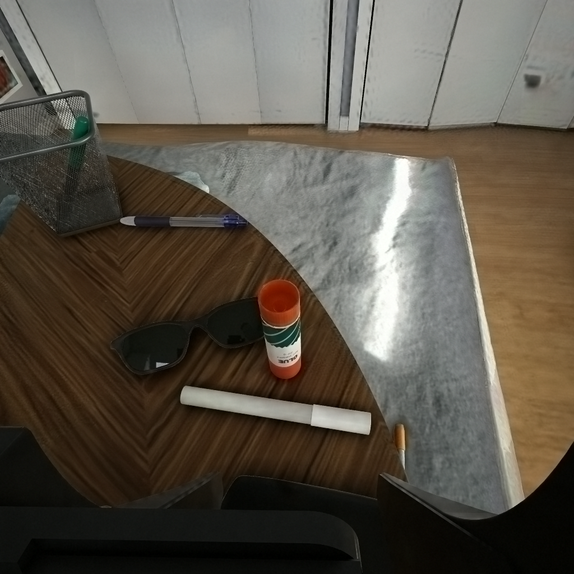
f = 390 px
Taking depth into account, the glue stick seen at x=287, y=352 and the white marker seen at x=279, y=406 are 1.8 in apart.
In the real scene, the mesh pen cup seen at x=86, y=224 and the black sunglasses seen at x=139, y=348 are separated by 7.2 in, point to point.
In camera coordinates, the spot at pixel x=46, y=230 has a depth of 17.0 in.
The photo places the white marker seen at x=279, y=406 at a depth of 11.5 in.
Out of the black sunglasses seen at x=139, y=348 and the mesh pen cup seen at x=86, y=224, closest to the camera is the black sunglasses.
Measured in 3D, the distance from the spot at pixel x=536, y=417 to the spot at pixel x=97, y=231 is 54.0 in.
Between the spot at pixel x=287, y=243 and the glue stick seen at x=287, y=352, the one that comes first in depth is the glue stick seen at x=287, y=352.
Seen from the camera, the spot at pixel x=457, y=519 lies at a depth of 3.2 in.
